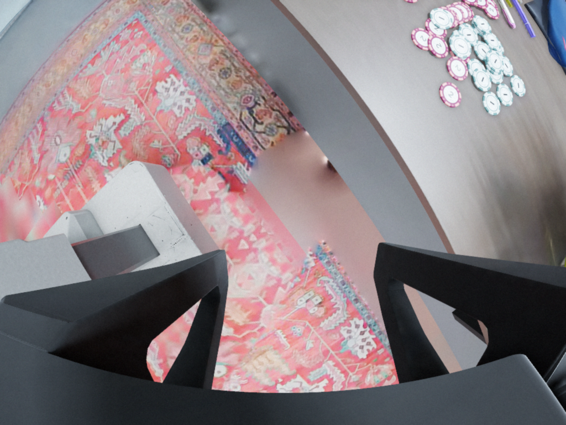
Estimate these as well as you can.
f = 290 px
How far must I push the gripper forward so the fingertips line up with the white poker chip near (494, 109)?
Answer:
I'd say 29.4 centimeters.
How far must I push the gripper forward so the fingertips line up with the poker chip near (447, 89)?
Answer:
I'd say 29.9 centimeters.
How far must I push the gripper forward so the fingertips line up with point (457, 94)?
Answer:
I'd say 29.7 centimeters.
If you want to line up with the white poker chip near (494, 109), is it a left or a right move?
Answer:
The answer is right.
